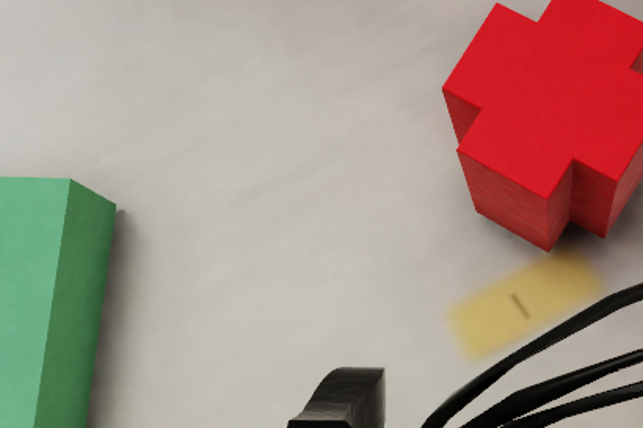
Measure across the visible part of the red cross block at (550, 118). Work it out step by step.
Actual size ≈ 5.2 cm
Endpoints: (492, 220), (613, 8)
Size in pixels = sqrt((613 - 492)^2 + (220 - 8)^2) = 244 px
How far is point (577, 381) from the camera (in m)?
0.07
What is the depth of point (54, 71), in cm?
22.3
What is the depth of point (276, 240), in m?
0.20
